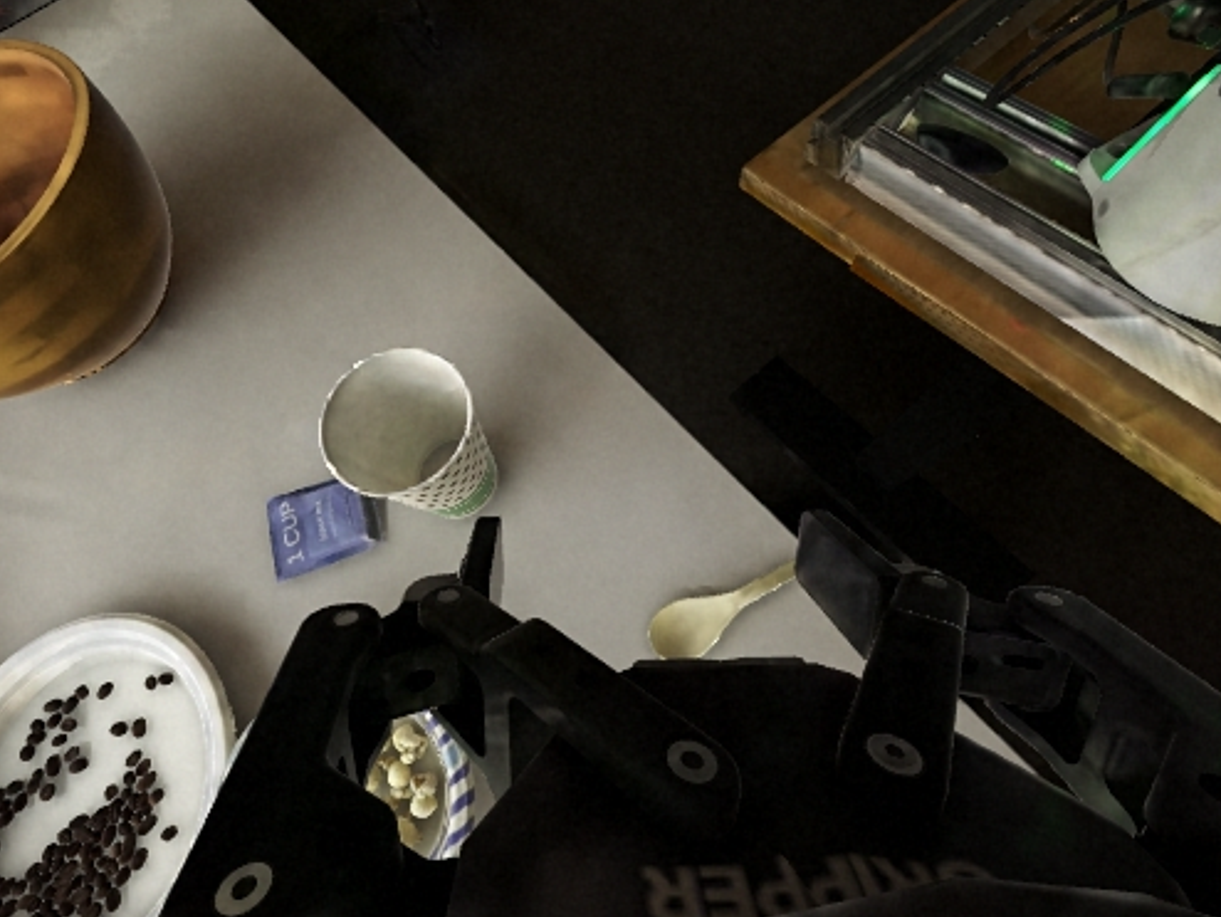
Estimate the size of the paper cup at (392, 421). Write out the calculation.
Physical span ≈ 9.8 cm
Edges: (325, 403), (489, 448)
Apparent span = √((489 − 325)² + (448 − 403)²) = 170 px
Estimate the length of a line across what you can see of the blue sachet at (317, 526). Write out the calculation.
Physical span ≈ 8.1 cm
Edges: (270, 541), (375, 508)
Apparent span = √((375 − 270)² + (541 − 508)²) = 110 px
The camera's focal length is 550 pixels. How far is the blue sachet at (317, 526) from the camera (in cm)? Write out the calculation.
Distance from the camera = focal length × physical span / apparent span = 550 × 8.1 / 110 = 40.5 cm
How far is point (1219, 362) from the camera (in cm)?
33.0
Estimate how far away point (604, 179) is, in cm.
158.8
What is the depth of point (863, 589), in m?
0.126
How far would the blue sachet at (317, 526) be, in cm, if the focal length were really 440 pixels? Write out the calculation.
Distance from the camera = focal length × physical span / apparent span = 440 × 8.1 / 110 = 32.4 cm
